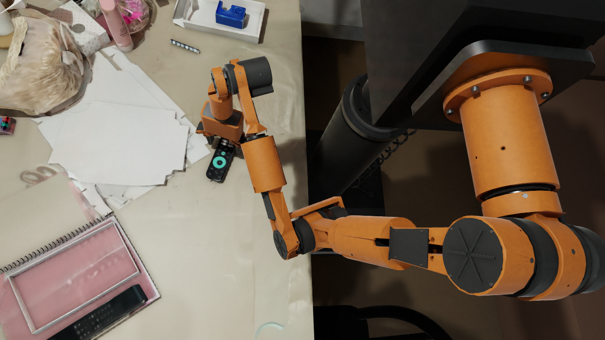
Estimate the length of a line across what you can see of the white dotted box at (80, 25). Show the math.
True size ~ 7.5 cm
Opposite edges: (70, 35), (90, 16)
Size in the image = sqrt((90 - 70)**2 + (35 - 16)**2) = 28 px
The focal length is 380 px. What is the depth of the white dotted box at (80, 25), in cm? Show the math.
Distance = focal length * true size / size in the image = 380 * 7.5 / 28 = 101.8 cm
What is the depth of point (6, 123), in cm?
89.7
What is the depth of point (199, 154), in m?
0.971
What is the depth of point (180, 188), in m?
0.935
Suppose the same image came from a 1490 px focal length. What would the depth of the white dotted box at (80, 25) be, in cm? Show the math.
Distance = focal length * true size / size in the image = 1490 * 7.5 / 28 = 399.1 cm
